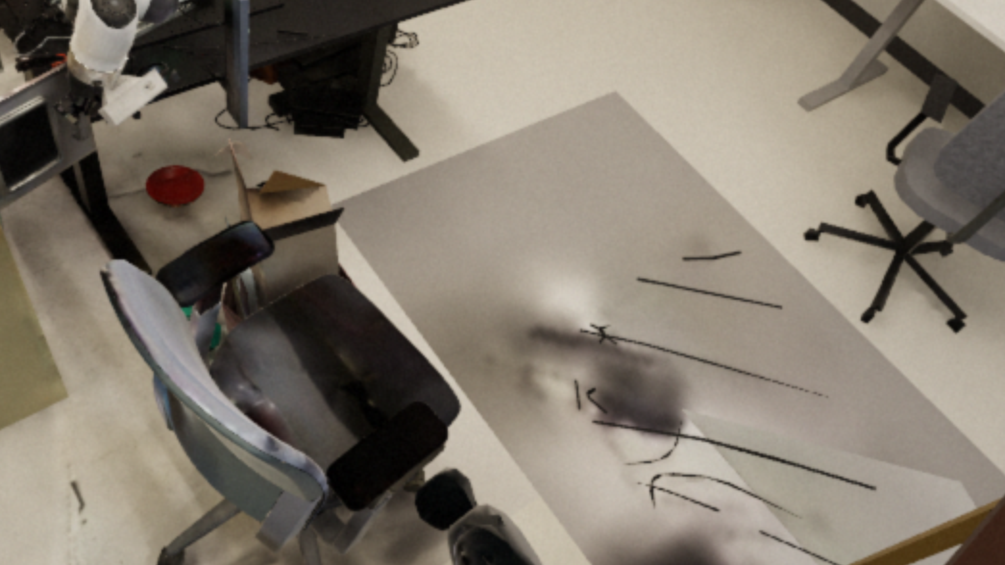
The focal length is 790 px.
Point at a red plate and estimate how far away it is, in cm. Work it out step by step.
Pixel: (187, 181)
Opposite edges: (146, 185), (203, 185)
Size in the image = 203 - 146 = 57 px
True size ≈ 17.2 cm
Depth = focal length · true size / size in the image = 790 · 17.2 / 57 = 238.4 cm
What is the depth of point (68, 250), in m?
2.332
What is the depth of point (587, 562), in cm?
212.0
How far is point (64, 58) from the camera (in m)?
1.788
